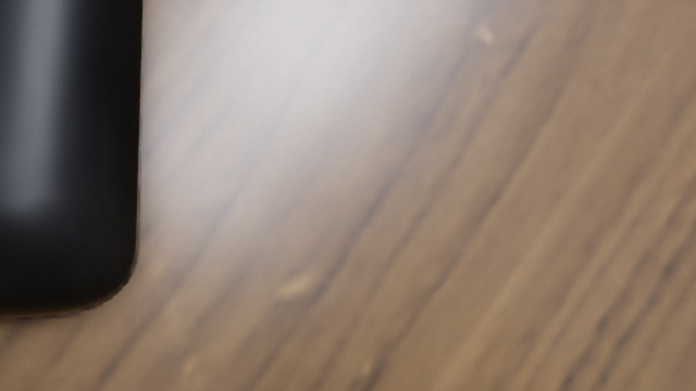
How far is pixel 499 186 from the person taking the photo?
11.7cm

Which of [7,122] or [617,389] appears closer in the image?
[7,122]

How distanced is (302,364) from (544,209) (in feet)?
0.158

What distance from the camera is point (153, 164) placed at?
0.112 m

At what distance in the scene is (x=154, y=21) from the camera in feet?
0.370

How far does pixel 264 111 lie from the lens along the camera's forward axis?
114 millimetres

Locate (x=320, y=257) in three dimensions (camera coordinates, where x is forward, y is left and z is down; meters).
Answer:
(0.114, 0.005, 0.010)

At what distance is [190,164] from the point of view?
11.3 cm

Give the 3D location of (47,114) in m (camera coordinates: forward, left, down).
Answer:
(0.099, 0.043, -0.012)

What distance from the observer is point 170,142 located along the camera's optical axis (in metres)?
0.112

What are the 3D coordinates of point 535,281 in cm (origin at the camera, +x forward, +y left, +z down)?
(11.7, -3.2, 1.5)

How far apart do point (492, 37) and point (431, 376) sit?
2.29 inches

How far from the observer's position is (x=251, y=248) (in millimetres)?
113

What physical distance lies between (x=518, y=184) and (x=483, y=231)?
10 millimetres

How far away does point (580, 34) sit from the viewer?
11.9 centimetres

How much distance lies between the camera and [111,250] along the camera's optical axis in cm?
10.4

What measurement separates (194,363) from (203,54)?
0.164ft

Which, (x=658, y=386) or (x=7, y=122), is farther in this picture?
(x=658, y=386)

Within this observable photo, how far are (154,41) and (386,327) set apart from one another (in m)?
0.060

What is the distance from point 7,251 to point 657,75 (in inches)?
4.26
